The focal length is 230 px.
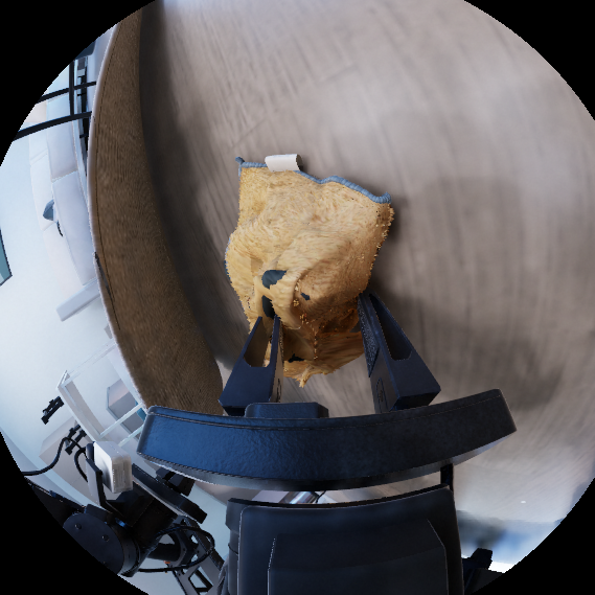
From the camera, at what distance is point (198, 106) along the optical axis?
14.5 cm

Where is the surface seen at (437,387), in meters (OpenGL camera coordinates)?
(0.045, -0.030, -0.062)

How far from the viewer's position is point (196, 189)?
213mm

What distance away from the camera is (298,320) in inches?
3.86

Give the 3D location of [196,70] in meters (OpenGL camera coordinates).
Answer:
(-0.095, 0.203, -0.122)

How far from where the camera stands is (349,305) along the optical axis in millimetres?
115

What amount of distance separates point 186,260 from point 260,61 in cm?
30.3

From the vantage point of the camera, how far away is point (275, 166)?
4.69 inches

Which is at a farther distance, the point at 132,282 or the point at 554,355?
the point at 132,282

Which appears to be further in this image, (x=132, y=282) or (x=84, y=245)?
(x=84, y=245)

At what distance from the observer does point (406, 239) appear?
0.101 meters

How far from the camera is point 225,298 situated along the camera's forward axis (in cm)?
29.3

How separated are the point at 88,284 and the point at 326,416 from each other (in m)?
1.725

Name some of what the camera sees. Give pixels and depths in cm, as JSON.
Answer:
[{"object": "orange cloth", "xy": [306, 256], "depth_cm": 9.2}]

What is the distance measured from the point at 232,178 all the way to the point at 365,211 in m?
0.125

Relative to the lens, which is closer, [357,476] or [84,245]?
[357,476]

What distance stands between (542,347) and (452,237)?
0.249 feet

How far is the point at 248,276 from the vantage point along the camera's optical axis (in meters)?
0.130
